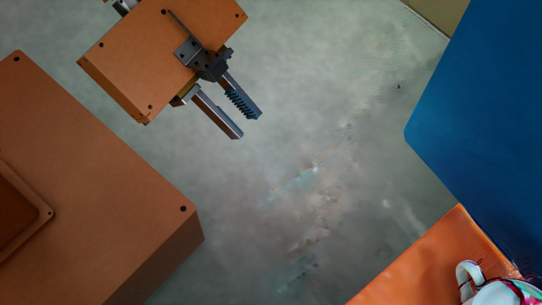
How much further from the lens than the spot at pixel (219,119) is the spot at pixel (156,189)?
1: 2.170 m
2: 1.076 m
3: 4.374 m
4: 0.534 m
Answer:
4: 0.534 m
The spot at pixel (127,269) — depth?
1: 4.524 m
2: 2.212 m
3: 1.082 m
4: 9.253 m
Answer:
3: 1.082 m
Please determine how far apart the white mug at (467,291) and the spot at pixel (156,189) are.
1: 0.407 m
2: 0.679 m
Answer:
2: 0.679 m
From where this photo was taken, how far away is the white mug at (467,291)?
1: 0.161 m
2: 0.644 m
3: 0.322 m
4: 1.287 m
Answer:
2: 0.644 m
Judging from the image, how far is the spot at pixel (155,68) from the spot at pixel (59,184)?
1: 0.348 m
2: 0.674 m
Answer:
2: 0.674 m
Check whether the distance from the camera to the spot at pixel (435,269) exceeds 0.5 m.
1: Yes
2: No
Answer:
1: Yes
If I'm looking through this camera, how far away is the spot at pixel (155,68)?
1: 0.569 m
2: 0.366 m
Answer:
1: 0.569 m
